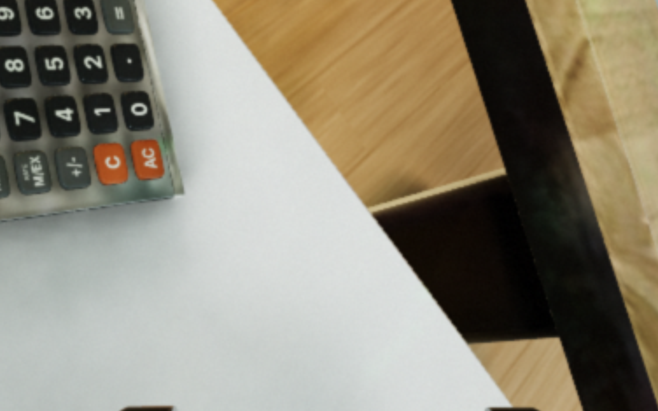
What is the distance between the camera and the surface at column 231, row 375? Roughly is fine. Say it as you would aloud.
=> Thirty-four centimetres
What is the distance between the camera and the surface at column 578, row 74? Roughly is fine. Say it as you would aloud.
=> Forty-eight centimetres
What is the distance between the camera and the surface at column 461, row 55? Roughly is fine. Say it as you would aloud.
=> One hundred fifty centimetres
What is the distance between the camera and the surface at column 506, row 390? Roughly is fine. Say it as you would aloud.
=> One hundred forty-two centimetres
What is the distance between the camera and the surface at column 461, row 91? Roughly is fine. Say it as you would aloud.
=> One hundred forty-nine centimetres
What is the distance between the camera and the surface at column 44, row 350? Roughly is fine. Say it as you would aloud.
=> Thirty-one centimetres
